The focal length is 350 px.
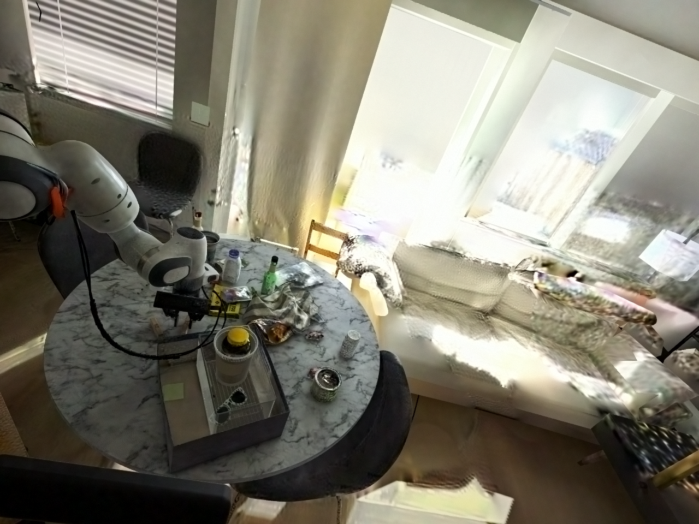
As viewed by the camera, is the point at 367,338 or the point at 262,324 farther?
the point at 367,338

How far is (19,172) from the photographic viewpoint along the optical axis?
501mm

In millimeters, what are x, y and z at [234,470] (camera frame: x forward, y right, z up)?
(837, -277, -499)

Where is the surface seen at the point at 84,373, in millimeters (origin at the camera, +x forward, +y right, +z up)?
(917, -694, -291)

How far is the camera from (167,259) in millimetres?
864

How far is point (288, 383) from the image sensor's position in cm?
107.8

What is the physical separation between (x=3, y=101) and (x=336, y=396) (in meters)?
2.21

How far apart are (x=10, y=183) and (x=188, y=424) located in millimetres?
659

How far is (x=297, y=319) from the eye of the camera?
1255mm

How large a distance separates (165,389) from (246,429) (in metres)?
0.28

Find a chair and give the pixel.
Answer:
(170,154)

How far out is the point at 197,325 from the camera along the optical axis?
1.15m

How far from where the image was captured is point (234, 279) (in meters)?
1.36

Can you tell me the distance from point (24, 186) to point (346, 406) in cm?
91.9

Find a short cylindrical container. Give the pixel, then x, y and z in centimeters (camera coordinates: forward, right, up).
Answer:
[323, 381], at (109.2, -8.3, -37.4)

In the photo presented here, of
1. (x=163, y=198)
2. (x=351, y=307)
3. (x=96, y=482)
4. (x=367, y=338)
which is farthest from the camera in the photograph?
(x=163, y=198)

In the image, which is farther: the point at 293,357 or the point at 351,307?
the point at 351,307

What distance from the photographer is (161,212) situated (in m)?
2.12

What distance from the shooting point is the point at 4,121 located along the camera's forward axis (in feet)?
1.81
